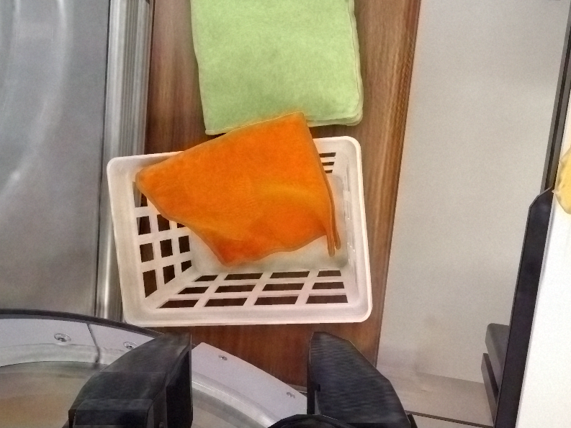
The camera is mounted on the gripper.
The light green towel at (302, 15) lies at roughly 37.6 centimeters from the camera.
When the point at (170, 116) and the white basket at (354, 271) are compared by camera distance, the farther is the point at (170, 116).
From the lens, the point at (75, 427) is about 11.2 centimeters away.
The distance separating the white basket at (354, 271) and the point at (170, 116) is roughly 16.5 centimeters.
